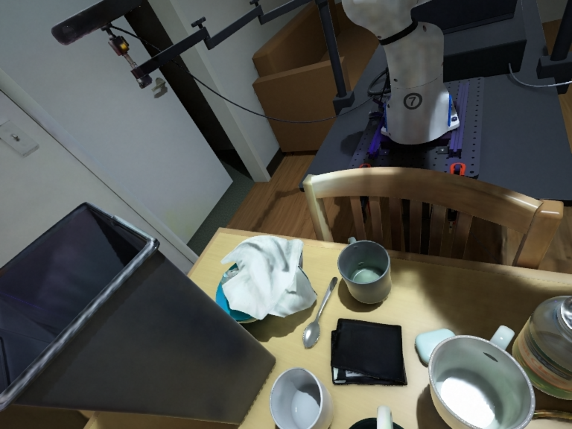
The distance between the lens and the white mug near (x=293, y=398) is 41.9 centimetres.
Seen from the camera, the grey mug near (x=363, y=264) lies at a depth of 52.6 centimetres.
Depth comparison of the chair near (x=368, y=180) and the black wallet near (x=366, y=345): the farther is the chair.
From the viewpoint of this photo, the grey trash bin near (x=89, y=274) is 38.7 centimetres away.
